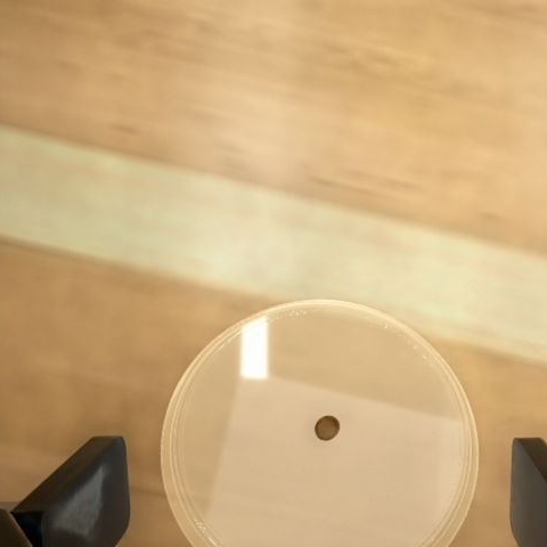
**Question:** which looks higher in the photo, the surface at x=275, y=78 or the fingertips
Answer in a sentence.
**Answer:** The surface at x=275, y=78 is higher in the photo.

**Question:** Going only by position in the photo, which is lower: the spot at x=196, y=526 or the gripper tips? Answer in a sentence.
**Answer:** In the photo, the spot at x=196, y=526 appears lower than the gripper tips.

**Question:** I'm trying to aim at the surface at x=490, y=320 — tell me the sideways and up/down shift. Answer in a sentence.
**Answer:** For a straight-on approach to the surface at x=490, y=320, shift the end effector 42 mm right and 31 mm up.

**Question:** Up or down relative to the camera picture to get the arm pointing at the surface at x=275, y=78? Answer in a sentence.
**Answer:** In image space, the end effector points at the surface at x=275, y=78 after moving up.

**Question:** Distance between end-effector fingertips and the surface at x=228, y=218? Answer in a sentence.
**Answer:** The gap from the gripper tips to the surface at x=228, y=218 is around 62 mm.

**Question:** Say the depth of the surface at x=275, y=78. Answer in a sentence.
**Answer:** Along the camera's viewing axis, the surface at x=275, y=78 is 157 mm out.

